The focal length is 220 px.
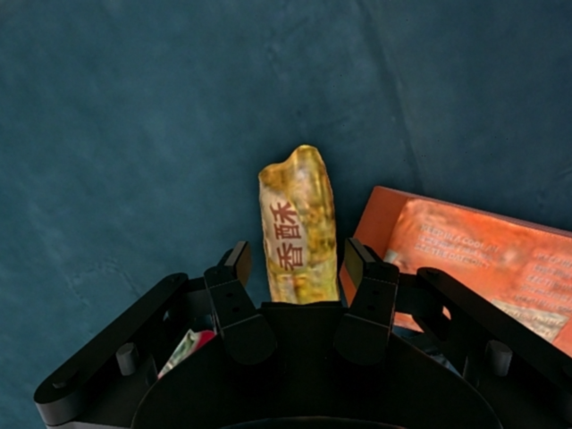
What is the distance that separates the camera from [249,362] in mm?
51

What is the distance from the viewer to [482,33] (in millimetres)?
151

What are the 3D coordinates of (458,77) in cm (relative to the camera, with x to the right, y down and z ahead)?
(12.0, -9.7, 15.8)

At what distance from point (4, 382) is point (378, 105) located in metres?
0.485

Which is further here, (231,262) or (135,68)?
(135,68)

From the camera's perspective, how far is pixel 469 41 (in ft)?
0.499

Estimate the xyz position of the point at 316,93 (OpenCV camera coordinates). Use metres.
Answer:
(0.022, -0.089, 0.162)

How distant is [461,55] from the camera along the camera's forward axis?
6.07 inches

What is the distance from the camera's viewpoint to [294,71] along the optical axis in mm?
158

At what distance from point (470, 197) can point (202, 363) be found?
21.5 centimetres

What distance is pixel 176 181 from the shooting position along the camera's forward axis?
7.10 inches

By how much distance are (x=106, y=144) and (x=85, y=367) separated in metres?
0.176

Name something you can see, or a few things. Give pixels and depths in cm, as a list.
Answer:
- yellow gold snack pack (301,239): 15.5 cm

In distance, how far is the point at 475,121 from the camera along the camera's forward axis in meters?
0.165

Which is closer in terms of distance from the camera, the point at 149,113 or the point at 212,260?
the point at 149,113

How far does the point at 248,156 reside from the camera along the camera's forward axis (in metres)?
0.174

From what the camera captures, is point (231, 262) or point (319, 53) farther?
point (319, 53)

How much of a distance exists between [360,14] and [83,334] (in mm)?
377
